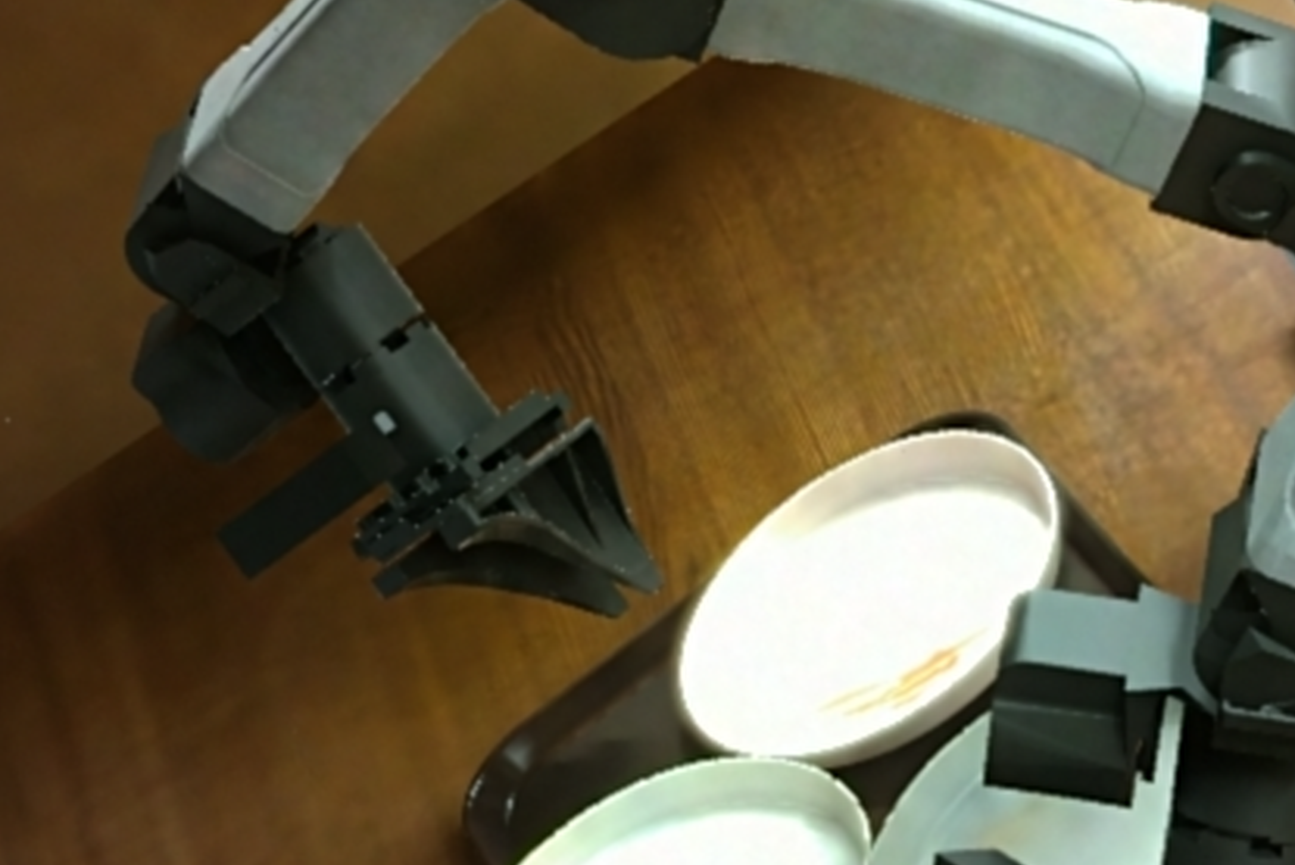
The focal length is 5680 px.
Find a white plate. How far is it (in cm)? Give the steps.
Location: (894, 526)
Endpoints: (705, 732), (1044, 477)
Size in the image = sqrt((1044 - 705)**2 + (732 - 477)**2) = 424 px
Physical size ~ 18.4 cm
Distance = focal length * physical size / size in the image = 5680 * 18.4 / 424 = 246.5 cm
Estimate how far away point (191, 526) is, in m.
2.819
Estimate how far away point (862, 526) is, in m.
2.515
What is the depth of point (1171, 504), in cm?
242.2
